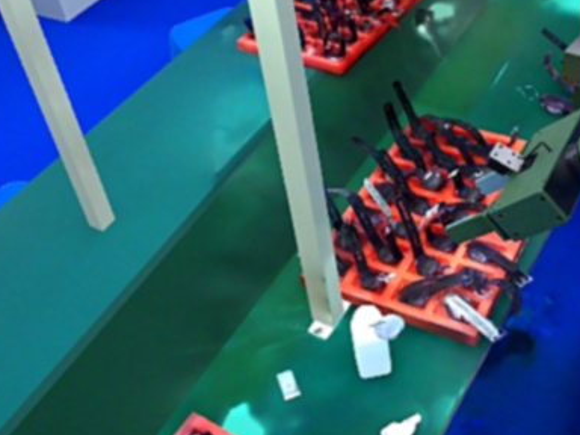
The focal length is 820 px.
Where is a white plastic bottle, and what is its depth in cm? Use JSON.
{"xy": [373, 330], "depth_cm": 127.0}
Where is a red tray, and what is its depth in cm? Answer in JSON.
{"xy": [339, 2], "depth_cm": 218.5}
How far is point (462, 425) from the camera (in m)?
2.075
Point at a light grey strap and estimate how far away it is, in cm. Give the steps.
Location: (461, 304)
Edge pixels: (442, 297), (505, 334)
Size in pixels = sqrt((505 - 442)**2 + (334 - 297)**2) = 73 px
Physical size ~ 12.5 cm
Distance from the camera = focal length * physical size / size in pixels = 820 * 12.5 / 73 = 140.4 cm
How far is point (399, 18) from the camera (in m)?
2.167
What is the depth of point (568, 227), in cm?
252.9
